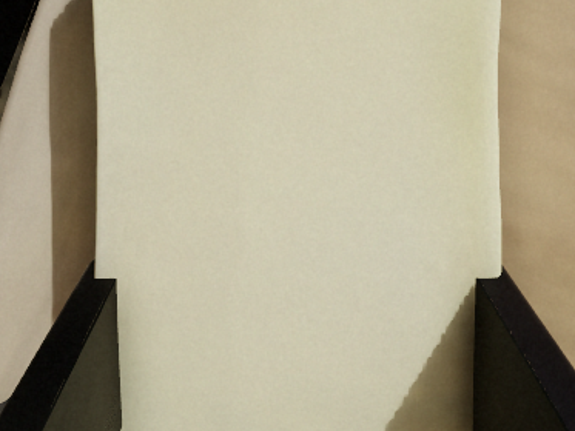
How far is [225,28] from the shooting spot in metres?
0.066

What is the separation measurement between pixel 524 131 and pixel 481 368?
2.16 inches

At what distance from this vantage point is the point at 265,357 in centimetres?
7.0

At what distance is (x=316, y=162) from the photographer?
6.8 cm

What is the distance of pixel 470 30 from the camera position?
6.5 cm

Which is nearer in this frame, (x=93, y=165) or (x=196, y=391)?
(x=196, y=391)

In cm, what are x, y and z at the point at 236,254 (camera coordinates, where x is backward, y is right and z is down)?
(-6.8, -0.8, 0.6)

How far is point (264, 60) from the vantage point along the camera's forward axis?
0.066 meters

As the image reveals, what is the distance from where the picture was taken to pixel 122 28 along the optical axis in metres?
0.064

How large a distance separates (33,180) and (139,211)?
0.134 ft

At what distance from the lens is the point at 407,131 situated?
6.8 centimetres

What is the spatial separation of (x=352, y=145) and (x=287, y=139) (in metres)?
0.011

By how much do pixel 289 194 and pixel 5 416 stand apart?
46mm

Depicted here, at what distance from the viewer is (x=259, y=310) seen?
0.227ft

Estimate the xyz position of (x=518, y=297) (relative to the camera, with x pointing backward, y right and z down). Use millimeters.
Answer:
(-65, 35, 12)

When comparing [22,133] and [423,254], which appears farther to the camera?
[22,133]

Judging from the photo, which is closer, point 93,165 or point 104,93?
point 104,93

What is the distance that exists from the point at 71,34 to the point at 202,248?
0.060 m

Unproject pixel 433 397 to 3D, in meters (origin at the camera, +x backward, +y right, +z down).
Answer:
(-0.070, 0.024, 0.029)

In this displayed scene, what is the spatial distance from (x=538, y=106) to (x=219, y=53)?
72 millimetres

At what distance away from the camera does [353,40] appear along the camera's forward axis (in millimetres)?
66
